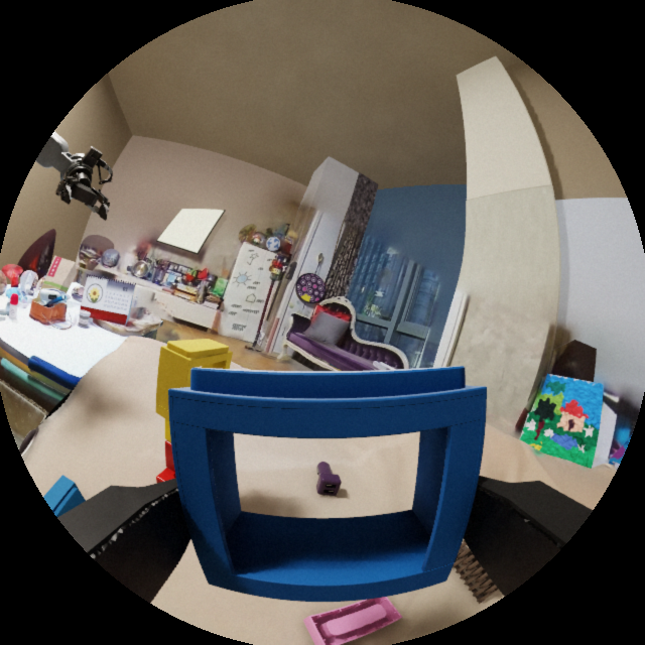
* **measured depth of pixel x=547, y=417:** 36 cm.
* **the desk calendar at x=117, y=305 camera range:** 67 cm.
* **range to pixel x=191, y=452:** 3 cm.
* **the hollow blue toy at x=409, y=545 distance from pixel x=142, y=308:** 143 cm.
